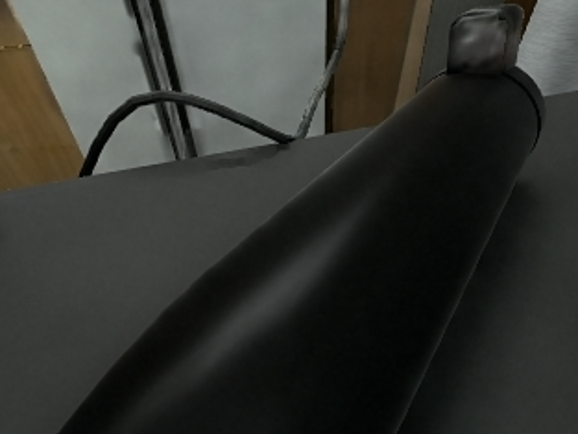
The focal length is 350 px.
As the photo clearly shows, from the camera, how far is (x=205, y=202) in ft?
0.401

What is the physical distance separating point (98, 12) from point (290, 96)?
1.983ft

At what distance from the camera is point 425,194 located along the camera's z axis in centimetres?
6.2

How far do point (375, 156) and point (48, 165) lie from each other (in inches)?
61.30

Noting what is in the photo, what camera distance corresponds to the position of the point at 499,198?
0.076 metres

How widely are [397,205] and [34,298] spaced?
0.097 meters

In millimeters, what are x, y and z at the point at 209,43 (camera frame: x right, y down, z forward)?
(-237, -539, 976)

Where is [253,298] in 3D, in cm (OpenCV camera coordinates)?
(-0.4, 0.9, 4.7)

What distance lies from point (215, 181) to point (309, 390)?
0.100m

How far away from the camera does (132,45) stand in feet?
3.098

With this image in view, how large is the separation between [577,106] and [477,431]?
172 millimetres

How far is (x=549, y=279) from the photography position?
0.093 meters

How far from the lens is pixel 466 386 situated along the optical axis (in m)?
0.076

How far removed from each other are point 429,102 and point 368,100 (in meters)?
1.392

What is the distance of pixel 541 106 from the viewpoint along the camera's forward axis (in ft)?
0.328

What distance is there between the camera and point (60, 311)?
0.308ft

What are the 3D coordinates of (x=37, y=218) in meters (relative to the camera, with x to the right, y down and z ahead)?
(-0.085, -0.002, 0.120)

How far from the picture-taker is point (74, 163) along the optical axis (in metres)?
1.321
